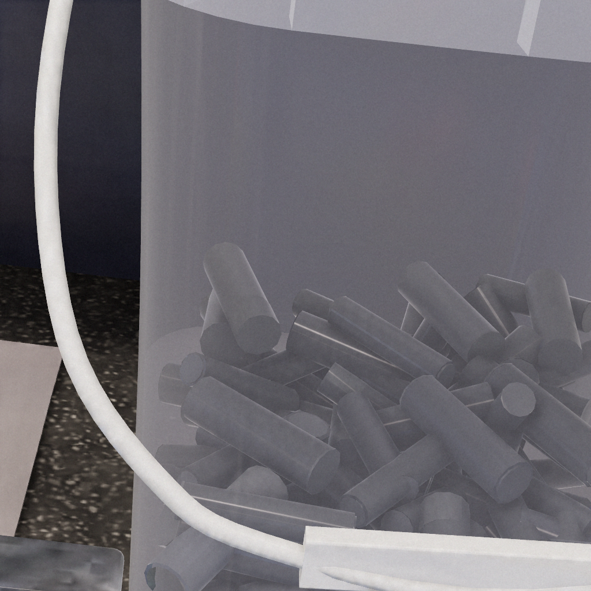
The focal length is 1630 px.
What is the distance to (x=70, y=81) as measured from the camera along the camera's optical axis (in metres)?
0.575

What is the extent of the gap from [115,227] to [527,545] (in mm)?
272

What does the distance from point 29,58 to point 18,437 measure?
140mm

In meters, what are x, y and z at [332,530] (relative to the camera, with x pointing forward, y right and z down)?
(0.370, 0.008, 0.053)

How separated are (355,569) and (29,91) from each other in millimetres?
269

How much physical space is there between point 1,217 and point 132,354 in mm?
78

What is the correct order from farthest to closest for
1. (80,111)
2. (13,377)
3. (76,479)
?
1. (80,111)
2. (13,377)
3. (76,479)

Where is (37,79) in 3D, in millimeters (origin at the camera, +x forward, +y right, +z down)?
(574, -91, -76)

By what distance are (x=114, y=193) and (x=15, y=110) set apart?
47 mm

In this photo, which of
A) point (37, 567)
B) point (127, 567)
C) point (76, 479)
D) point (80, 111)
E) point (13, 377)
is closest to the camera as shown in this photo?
point (37, 567)

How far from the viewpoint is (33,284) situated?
601mm

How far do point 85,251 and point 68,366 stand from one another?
0.244m

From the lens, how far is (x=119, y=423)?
1.204 ft

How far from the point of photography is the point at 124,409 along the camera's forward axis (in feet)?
1.765

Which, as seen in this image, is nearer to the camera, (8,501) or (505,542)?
(505,542)

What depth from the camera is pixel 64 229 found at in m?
0.604

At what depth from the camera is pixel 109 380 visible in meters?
0.552

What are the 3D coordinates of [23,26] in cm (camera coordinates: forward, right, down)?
(56.5, -9.4, -9.3)

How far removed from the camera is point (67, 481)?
1.638 feet

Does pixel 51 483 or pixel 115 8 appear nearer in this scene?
pixel 51 483

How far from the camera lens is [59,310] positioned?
0.368 meters

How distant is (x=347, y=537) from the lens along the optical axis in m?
0.369
